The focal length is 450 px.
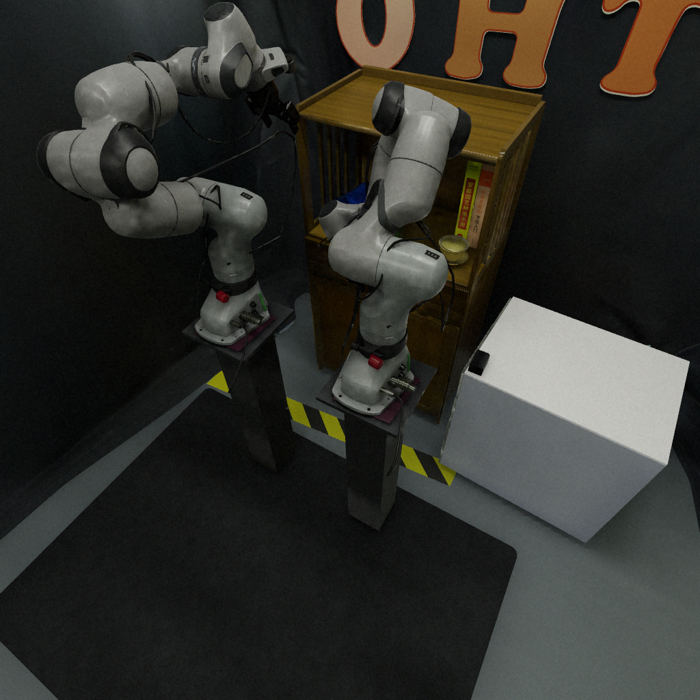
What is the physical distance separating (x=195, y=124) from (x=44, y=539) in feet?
5.52

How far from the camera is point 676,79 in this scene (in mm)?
1406

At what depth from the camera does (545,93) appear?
159.1 centimetres

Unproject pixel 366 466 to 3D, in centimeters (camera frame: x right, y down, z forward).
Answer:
(4.9, 35.3, 136.8)

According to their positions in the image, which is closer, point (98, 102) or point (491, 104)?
point (98, 102)

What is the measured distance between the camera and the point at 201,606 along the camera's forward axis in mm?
1522

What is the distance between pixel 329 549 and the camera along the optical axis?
1643mm

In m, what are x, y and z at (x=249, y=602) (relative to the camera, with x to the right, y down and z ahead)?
(-0.339, 0.856, 1.529)

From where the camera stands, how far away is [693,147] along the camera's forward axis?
1.49 meters

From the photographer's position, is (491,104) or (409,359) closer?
(409,359)

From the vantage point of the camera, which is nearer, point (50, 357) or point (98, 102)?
point (98, 102)

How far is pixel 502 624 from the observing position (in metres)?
1.48

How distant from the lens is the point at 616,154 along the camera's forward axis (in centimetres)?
159.6

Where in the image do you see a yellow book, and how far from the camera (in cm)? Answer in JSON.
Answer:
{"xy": [470, 196], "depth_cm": 145.7}

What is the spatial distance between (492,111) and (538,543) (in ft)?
4.84

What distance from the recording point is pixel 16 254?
1.45 m

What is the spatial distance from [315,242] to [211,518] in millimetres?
1114

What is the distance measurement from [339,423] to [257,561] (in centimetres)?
65.1
